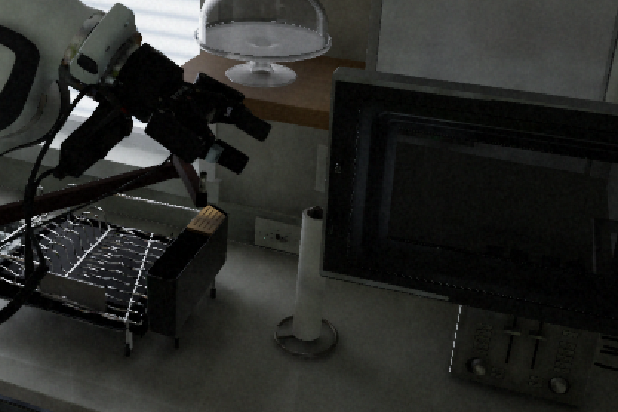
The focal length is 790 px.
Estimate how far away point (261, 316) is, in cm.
174.2
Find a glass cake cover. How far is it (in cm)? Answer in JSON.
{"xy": [276, 11], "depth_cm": 148.0}
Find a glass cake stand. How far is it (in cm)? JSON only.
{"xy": [255, 74], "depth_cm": 160.5}
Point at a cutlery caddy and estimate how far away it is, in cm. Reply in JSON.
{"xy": [203, 239], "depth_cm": 183.5}
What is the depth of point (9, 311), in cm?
74.4
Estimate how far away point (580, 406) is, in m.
1.528
